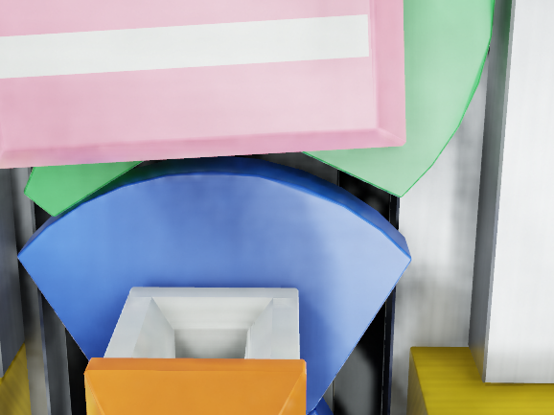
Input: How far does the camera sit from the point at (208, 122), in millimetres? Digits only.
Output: 65
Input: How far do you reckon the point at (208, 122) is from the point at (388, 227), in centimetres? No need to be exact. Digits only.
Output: 4
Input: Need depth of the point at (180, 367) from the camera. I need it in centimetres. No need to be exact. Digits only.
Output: 8
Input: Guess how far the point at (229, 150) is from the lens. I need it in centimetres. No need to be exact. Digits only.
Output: 7
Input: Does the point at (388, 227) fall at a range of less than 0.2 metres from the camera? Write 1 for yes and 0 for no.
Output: 1
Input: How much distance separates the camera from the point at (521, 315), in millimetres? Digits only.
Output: 94
